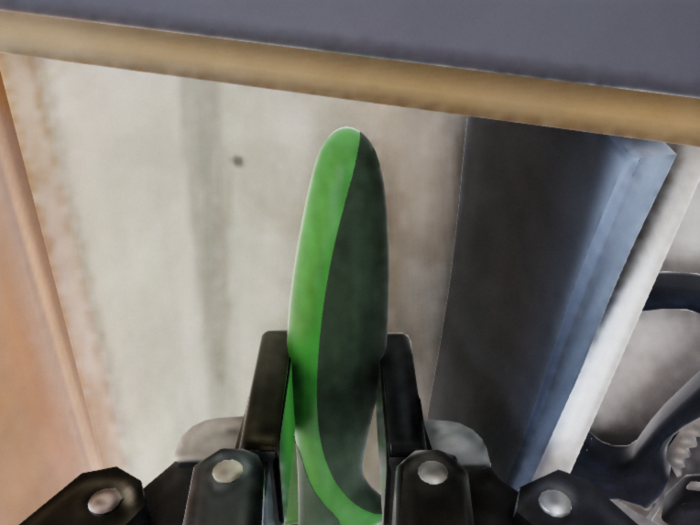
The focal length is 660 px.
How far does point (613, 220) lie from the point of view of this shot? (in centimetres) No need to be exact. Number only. 9
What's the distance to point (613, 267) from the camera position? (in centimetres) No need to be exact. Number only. 9
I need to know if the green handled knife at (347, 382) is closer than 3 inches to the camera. No
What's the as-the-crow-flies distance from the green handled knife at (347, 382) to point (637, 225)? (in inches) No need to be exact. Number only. 3
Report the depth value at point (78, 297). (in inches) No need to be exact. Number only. 5
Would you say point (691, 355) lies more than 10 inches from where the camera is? No
